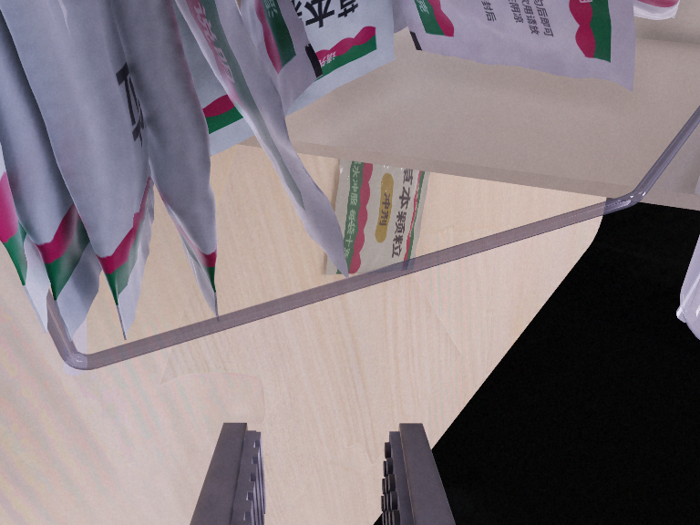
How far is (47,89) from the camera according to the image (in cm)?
5.0

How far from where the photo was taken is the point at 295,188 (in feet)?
0.238

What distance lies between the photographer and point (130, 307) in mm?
72

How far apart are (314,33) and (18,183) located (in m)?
0.092

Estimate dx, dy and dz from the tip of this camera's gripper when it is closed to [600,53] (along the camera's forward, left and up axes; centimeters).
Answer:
(0.9, -6.0, 9.0)

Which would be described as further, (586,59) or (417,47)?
(417,47)

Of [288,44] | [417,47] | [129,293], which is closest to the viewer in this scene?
[129,293]

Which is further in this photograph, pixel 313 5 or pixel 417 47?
pixel 417 47

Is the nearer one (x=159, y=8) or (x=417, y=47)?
(x=159, y=8)

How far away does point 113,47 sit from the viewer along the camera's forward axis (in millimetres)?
57

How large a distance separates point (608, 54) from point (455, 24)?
0.038m

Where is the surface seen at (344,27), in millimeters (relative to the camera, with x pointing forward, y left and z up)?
(139, 1, 56)

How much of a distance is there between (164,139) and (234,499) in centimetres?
6.7

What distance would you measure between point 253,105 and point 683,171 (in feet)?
0.293

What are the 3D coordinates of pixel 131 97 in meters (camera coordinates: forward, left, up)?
(0.062, 0.024, 0.018)

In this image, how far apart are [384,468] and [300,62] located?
8.8 cm

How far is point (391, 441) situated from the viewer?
4.56 inches

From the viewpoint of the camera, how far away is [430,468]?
0.358ft

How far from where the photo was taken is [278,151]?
0.221ft

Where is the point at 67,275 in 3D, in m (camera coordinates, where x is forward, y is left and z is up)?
(0.065, 0.032, -0.002)

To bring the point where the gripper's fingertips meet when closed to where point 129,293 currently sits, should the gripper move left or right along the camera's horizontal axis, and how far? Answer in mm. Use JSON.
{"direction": "left", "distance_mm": 22}

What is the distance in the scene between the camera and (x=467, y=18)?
14.2 centimetres

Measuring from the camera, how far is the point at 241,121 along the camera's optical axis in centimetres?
12.5

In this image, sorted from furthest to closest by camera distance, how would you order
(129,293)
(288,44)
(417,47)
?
(417,47) > (288,44) > (129,293)

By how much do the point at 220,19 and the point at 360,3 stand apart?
0.099 m

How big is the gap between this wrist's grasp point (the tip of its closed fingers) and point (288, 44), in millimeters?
90

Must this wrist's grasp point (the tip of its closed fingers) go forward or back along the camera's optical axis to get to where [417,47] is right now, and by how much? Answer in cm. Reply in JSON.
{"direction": "forward", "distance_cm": 4.6}
